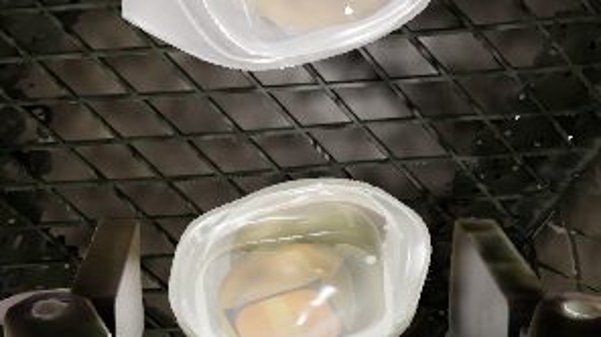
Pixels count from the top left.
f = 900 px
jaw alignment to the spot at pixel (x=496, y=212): right 4 cm / up 1 cm
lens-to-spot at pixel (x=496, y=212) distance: 18 cm
